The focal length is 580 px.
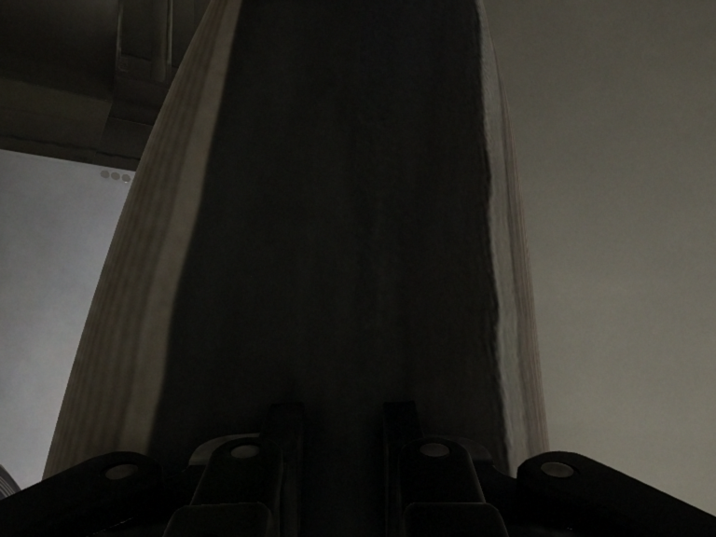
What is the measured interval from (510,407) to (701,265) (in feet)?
5.14

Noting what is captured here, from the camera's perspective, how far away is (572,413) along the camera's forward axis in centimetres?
175.6

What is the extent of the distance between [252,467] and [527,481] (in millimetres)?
41

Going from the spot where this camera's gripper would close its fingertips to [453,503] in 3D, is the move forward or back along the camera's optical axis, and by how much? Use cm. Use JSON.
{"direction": "back", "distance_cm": 6.8}

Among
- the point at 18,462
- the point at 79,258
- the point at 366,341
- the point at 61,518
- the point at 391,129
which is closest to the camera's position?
the point at 61,518

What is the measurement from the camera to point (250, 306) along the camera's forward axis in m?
0.13

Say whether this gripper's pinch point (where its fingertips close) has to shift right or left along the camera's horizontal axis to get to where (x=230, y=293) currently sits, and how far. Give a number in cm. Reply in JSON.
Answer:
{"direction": "left", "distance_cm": 2.6}

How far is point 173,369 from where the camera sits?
0.403ft

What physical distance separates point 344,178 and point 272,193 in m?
0.02

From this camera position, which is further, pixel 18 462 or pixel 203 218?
pixel 18 462

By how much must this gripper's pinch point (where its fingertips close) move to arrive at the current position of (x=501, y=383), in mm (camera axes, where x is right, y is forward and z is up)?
(38, 2, 8)

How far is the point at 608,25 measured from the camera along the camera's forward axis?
5.809 feet

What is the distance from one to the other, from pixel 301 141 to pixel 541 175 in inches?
75.51

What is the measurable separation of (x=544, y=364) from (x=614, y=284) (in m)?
0.35

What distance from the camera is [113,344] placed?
5.04 inches

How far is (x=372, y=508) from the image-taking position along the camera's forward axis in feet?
0.36

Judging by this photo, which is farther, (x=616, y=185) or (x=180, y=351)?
(x=616, y=185)

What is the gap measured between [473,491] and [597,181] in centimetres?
184.0

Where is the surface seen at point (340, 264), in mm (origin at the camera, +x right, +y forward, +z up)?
(-4, 138, 1)

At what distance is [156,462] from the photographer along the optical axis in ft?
0.30

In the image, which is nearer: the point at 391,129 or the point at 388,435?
the point at 388,435

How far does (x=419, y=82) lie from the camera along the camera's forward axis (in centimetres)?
17.4

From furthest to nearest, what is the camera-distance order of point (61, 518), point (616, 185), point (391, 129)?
point (616, 185), point (391, 129), point (61, 518)

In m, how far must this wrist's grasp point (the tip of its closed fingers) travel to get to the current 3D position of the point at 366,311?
0.03

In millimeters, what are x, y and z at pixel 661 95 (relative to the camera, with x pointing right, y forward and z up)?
(835, 1602, 476)

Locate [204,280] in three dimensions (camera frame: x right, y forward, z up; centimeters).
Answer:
(-3.5, 13.3, -0.3)

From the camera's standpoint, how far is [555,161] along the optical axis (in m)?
1.90
